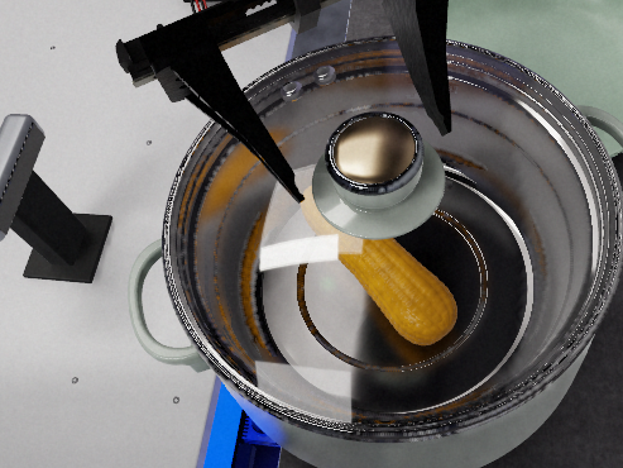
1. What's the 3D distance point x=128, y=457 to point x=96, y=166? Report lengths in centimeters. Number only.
25.0
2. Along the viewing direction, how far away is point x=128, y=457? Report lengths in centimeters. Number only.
45.4
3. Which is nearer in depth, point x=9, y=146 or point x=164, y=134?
point x=9, y=146
